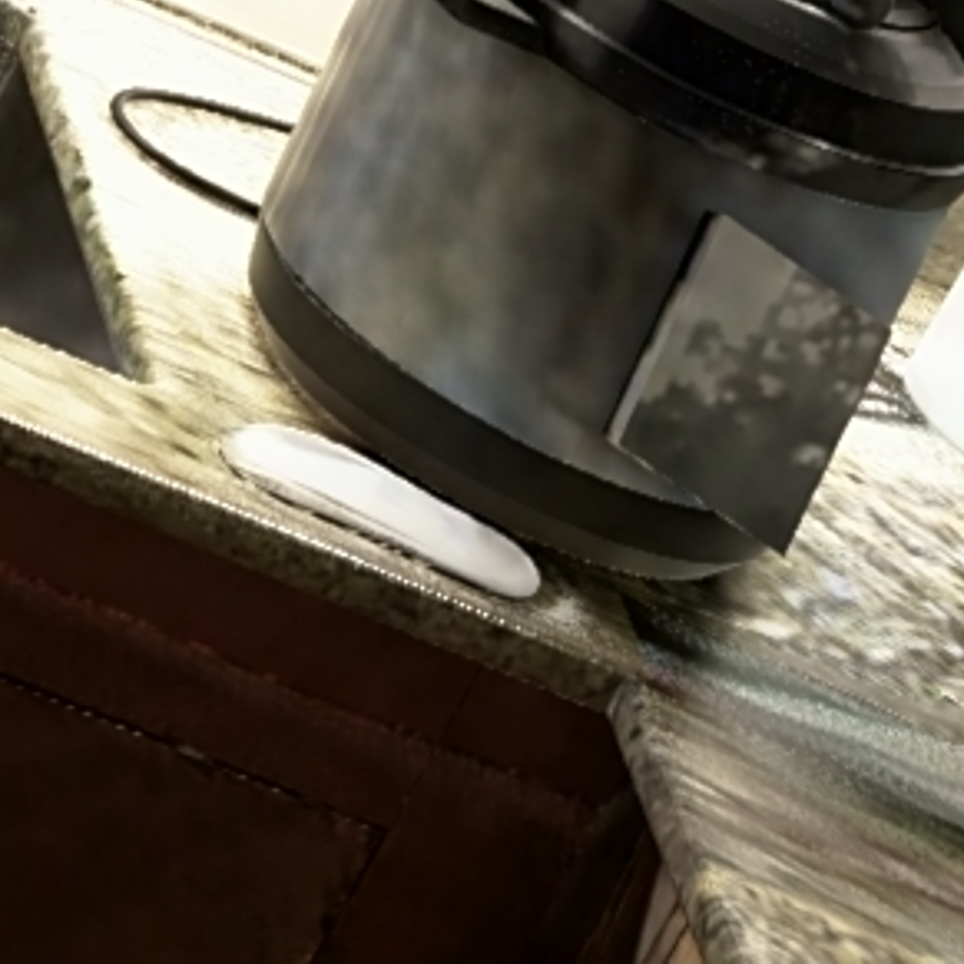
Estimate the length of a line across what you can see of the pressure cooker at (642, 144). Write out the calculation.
Physical span ≈ 24.2 cm
Endpoints: (354, 0), (913, 280)
Span in the image = √((913 − 354)² + (280 − 0)²) = 625 px
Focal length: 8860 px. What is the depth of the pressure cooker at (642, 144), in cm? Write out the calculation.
Distance from the camera = focal length × physical span / span in the image = 8860 × 24.2 / 625 = 343.1 cm
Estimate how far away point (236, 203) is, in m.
3.632
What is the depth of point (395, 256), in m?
3.417
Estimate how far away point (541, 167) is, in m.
3.381
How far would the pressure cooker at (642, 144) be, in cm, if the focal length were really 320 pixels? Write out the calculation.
Distance from the camera = focal length × physical span / span in the image = 320 × 24.2 / 625 = 12.4 cm
